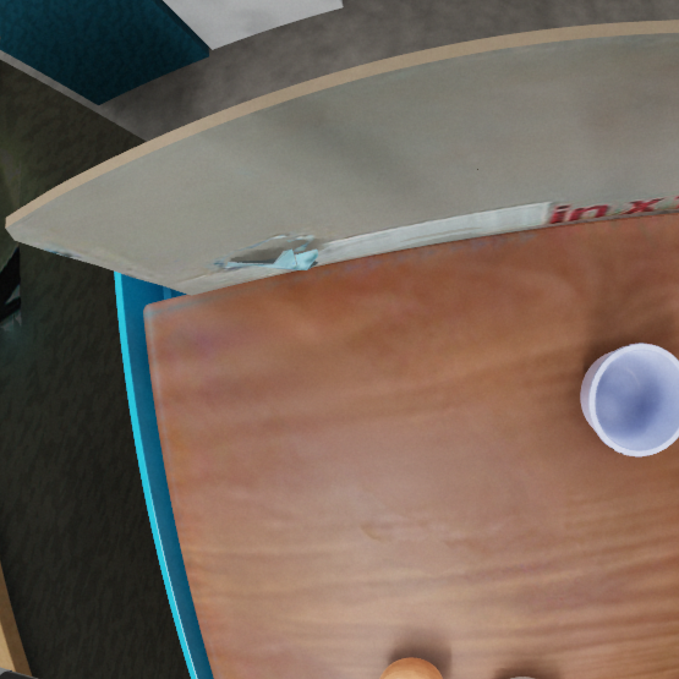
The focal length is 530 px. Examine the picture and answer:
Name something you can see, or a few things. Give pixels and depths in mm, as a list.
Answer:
- pale lavender cup (642,377): 248 mm

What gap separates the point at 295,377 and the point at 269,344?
0.99 inches

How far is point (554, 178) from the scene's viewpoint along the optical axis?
0.206 metres

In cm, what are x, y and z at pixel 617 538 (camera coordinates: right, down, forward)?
(15.5, 10.9, 25.2)

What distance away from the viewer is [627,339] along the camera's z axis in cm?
25.6

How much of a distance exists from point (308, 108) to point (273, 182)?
0.049 metres

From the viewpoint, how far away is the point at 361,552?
0.291 metres

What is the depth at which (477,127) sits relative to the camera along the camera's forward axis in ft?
0.529

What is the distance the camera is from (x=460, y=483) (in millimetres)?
277

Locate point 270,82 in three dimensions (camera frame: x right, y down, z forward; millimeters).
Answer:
(-173, -637, 1203)

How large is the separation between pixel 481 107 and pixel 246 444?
0.770ft

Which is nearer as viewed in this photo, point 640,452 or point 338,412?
point 640,452

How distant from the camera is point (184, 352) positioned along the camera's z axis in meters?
0.326

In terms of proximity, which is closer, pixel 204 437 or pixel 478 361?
pixel 478 361

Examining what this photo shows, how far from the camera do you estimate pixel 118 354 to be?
34.94 inches

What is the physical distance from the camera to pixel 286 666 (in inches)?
11.85

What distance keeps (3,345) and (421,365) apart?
2.028ft
